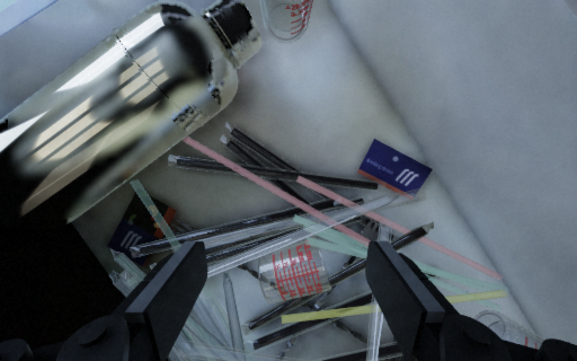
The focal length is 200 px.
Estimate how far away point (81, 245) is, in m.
0.184
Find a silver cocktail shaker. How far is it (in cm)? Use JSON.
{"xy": [127, 131], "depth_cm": 12.5}
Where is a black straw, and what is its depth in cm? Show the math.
Pixel: (248, 157)
Opposite edges: (221, 137), (257, 165)
Apparent size = √((257 − 221)² + (165 − 137)²) = 46 px
Real size ≈ 4.2 cm
Distance from the camera = focal length × real size / apparent size = 200 × 4.2 / 46 = 18.3 cm
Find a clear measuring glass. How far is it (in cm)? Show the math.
Pixel: (274, 271)
Opposite edges: (259, 281), (324, 262)
Apparent size = √((324 − 259)² + (281 − 262)²) = 68 px
Real size ≈ 5.1 cm
Distance from the camera = focal length × real size / apparent size = 200 × 5.1 / 68 = 15.0 cm
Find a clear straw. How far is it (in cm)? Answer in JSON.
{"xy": [285, 240], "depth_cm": 16.1}
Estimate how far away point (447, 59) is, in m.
0.122
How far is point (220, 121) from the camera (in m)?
0.187
